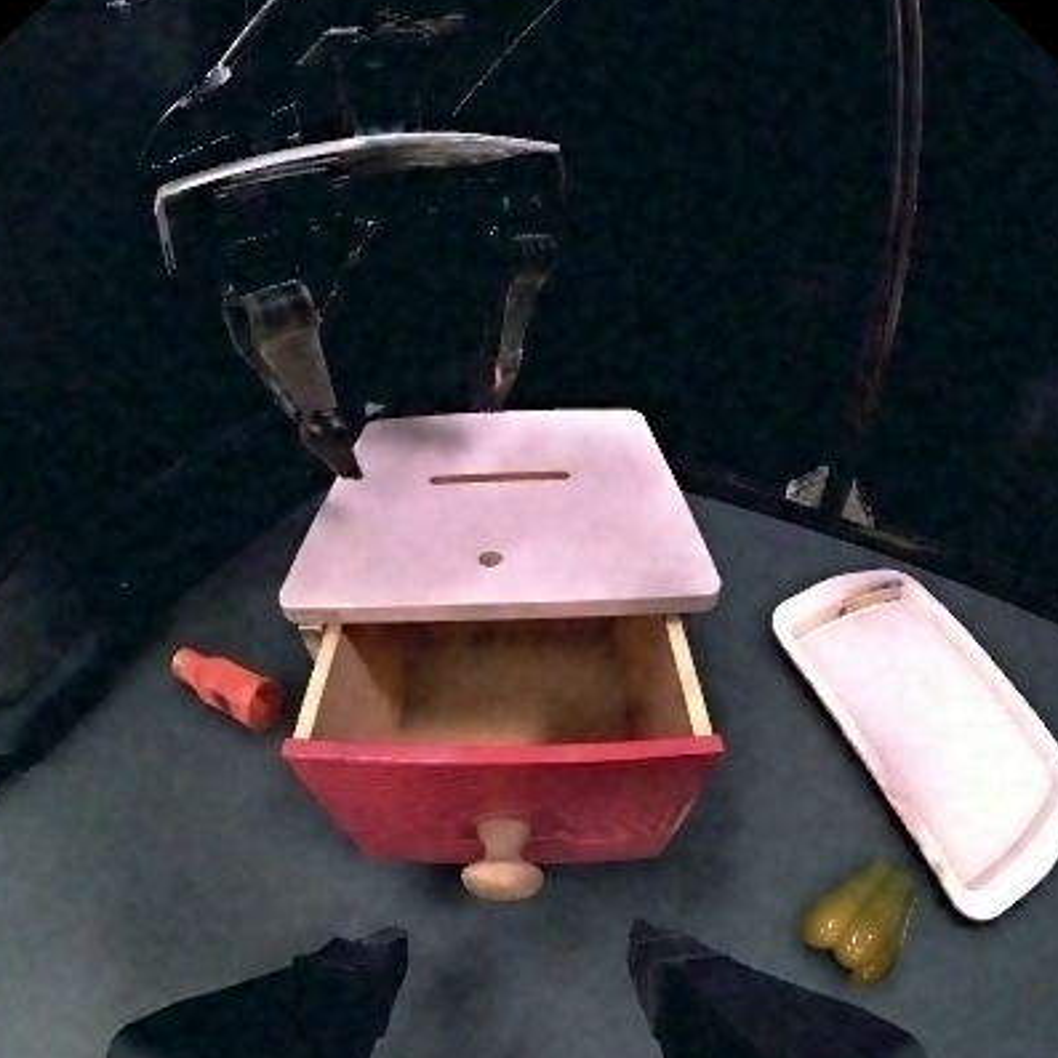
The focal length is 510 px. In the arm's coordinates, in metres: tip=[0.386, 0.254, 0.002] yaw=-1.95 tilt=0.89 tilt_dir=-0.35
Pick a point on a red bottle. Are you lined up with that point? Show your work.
Red bottle: pixel (214, 680)
Going straight down, the gripper lands at: (526, 966)
Offset right in the picture ≈ -0.164 m
Offset up in the picture ≈ 0.122 m
Picture right, in the arm's axes = (cos(yaw), sin(yaw)) = (cos(-1.95), sin(-1.95)) = (-0.370, -0.929)
Picture up, in the arm's axes = (-sin(yaw), cos(yaw)) = (0.929, -0.370)
Move = offset right · picture right + offset up · picture up = -0.164 · (-0.370, -0.929) + 0.122 · (0.929, -0.370) = (0.174, 0.107) m
Target = tip + move = (0.386, 0.254) + (0.174, 0.107) = (0.560, 0.361) m
Distance to move = √(0.174² + 0.107²) = 0.204 m
Lined up (within 0.02 m)? 0.204 ≥ 0.02, so no
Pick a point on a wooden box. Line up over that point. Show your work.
Wooden box: pixel (473, 590)
Going straight down, the gripper lands at: (526, 966)
Offset right in the picture ≈ -0.014 m
Offset up in the picture ≈ 0.099 m
Picture right, in the arm's axes = (cos(yaw), sin(yaw)) = (cos(-1.95), sin(-1.95)) = (-0.370, -0.929)
Picture up, in the arm's axes = (-sin(yaw), cos(yaw)) = (0.929, -0.370)
Move = offset right · picture right + offset up · picture up = -0.014 · (-0.370, -0.929) + 0.099 · (0.929, -0.370) = (0.097, -0.024) m
Target = tip + move = (0.386, 0.254) + (0.097, -0.024) = (0.483, 0.230) m
Distance to move = √(0.097² + (-0.024)²) = 0.100 m
Already lined up (within 0.02 m)? 0.100 ≥ 0.02, so no
